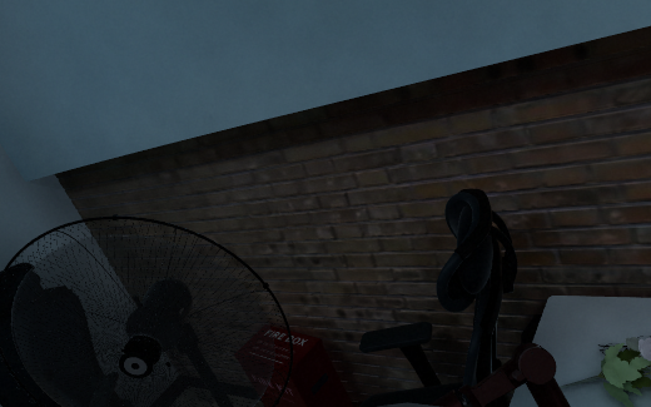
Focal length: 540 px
(1) What depth would a depth sensor at the camera report for point column 639, row 231? I need it in centimetres.
Solution: approximately 126 centimeters
(2) What is the true 3D distance from point column 441, row 211 to point column 639, row 231? I need it in centimetres.
Solution: approximately 51 centimeters
(3) How far is point column 308, row 59 from where the picture was taken? I need it in centimetres.
Solution: approximately 135 centimeters
(4) Tell me how far it is between point column 507, row 318 and point column 316, row 307. I need it in centimetres.
Solution: approximately 76 centimeters
(5) What's the depth to point column 441, row 211? I need it in centimetres.
Solution: approximately 154 centimeters
(6) Is point column 507, row 318 more than 300 centimeters from where the picture was taken? Answer yes or no.
Solution: no
(7) Find how much deeper point column 316, row 307 is than point column 486, row 226 in this image. I need it in centimetres.
Solution: approximately 100 centimeters
(8) Taking 360 centimeters as the threshold, is point column 303, row 321 beyond it from the camera? Answer yes or no.
Solution: no
